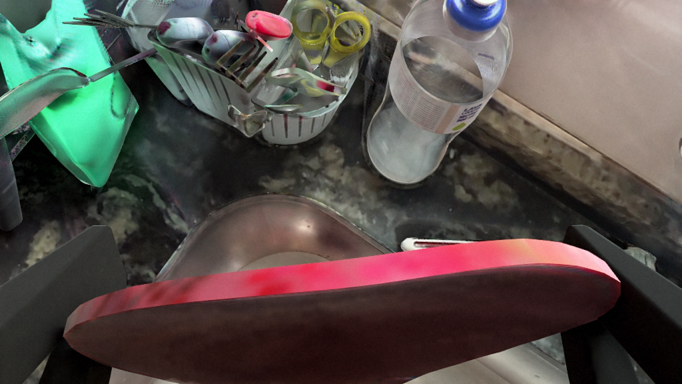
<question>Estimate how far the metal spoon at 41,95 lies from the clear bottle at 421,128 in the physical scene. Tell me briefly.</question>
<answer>Around 218 mm, point to point.</answer>
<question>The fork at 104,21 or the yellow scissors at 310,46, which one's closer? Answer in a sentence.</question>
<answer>It looks like the fork is nearer.</answer>
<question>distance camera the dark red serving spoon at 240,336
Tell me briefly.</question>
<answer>97 mm, roughly.</answer>
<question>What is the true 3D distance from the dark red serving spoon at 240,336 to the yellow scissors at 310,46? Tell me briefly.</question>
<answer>Around 352 mm, point to point.</answer>
